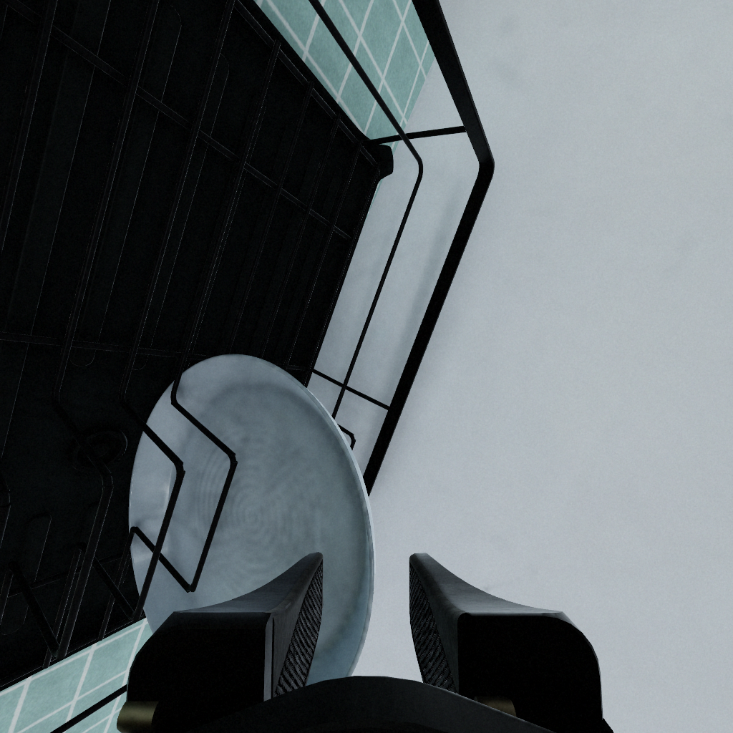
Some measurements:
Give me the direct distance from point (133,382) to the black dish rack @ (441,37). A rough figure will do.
approximately 0.25 m

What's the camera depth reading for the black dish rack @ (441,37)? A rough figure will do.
approximately 0.16 m

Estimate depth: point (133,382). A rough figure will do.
approximately 0.22 m

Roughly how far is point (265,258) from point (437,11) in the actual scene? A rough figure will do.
approximately 0.17 m

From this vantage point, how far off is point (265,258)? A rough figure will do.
approximately 0.26 m

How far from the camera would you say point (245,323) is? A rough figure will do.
approximately 0.27 m

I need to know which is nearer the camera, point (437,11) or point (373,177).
point (437,11)

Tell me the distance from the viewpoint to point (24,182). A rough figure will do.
approximately 0.15 m

